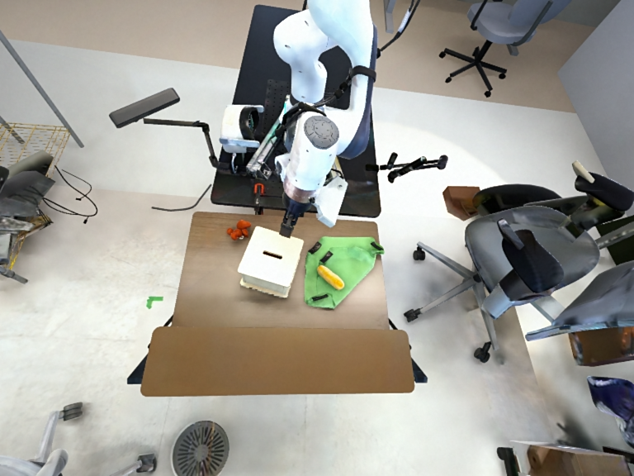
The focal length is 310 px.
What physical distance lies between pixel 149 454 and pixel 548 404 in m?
1.888

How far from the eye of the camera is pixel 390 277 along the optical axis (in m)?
1.807

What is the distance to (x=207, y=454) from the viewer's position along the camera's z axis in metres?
1.307

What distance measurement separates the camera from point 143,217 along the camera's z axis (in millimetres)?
1770

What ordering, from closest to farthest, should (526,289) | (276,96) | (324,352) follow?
(324,352) < (526,289) < (276,96)

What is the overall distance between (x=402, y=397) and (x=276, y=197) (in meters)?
1.158

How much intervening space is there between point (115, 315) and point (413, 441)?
1534 millimetres

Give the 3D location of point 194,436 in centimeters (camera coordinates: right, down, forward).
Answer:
(-52.3, 84.7, 132.9)

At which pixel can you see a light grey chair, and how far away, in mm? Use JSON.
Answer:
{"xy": [22, 468], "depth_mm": 839}

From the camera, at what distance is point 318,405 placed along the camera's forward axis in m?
1.449

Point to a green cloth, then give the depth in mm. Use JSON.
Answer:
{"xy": [352, 254], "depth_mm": 1026}

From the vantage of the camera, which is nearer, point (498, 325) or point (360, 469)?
point (360, 469)

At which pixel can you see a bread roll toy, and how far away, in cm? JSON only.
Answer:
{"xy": [334, 278], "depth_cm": 95.8}

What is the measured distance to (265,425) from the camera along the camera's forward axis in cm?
138.5

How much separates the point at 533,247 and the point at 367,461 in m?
1.127

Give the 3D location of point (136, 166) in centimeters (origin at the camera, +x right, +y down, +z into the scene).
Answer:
(-111.4, -44.1, 192.4)

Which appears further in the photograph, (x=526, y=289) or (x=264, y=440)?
(x=264, y=440)

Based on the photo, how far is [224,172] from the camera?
1.108m

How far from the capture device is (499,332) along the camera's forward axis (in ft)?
5.709

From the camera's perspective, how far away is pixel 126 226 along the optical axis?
5.679 ft

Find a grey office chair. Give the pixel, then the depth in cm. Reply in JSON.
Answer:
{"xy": [504, 245], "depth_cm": 103.0}

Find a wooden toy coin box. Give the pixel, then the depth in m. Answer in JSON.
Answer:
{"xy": [268, 268], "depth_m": 0.859}
